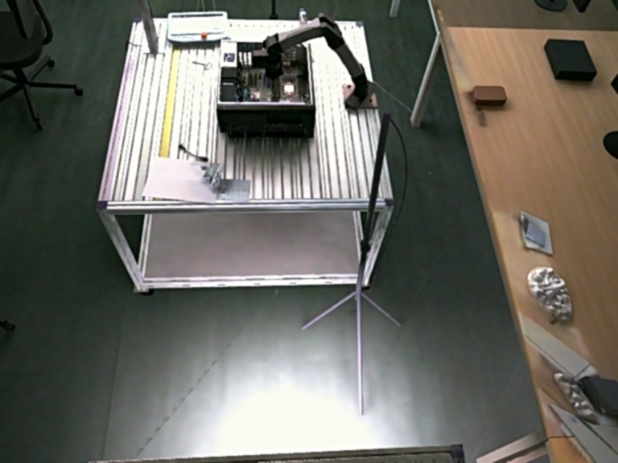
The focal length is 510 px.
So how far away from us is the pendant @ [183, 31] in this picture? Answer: ~8.5 ft
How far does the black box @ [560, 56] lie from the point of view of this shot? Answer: ~8.9 ft
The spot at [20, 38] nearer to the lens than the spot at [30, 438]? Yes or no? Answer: No
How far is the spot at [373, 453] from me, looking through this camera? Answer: ~5.3 ft
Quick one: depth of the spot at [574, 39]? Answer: ~9.5 ft
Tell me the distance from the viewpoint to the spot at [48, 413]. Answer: ~7.9 ft
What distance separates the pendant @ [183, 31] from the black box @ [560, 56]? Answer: ~6.4 ft
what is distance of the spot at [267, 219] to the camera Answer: ~9.4 ft
